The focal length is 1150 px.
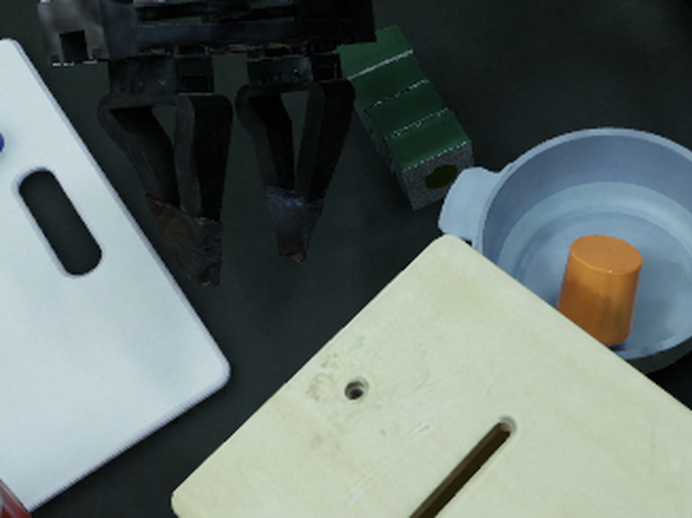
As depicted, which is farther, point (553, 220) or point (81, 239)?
point (81, 239)

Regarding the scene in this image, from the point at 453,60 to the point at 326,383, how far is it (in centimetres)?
27.1

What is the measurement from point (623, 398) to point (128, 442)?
253 millimetres

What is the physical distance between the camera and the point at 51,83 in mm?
687

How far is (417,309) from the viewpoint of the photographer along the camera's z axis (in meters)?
0.44

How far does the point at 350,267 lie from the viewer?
58.6cm

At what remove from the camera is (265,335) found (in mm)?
576

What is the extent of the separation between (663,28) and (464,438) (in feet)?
1.04

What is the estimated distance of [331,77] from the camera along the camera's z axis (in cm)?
49.9

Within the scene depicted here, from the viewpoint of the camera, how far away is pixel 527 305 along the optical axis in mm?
431

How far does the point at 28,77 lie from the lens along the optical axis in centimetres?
68.3

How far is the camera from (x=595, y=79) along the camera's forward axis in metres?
0.62

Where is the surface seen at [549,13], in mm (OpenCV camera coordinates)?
(115, -140, 646)

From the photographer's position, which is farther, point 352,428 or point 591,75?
point 591,75

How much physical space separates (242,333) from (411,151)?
124mm

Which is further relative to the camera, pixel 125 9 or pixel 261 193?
pixel 261 193

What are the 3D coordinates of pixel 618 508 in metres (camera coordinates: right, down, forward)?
(0.094, 0.086, 0.385)

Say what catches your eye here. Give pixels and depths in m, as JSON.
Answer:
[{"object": "green block", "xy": [420, 102], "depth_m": 0.582}, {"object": "wooden box", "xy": [481, 487], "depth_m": 0.399}]
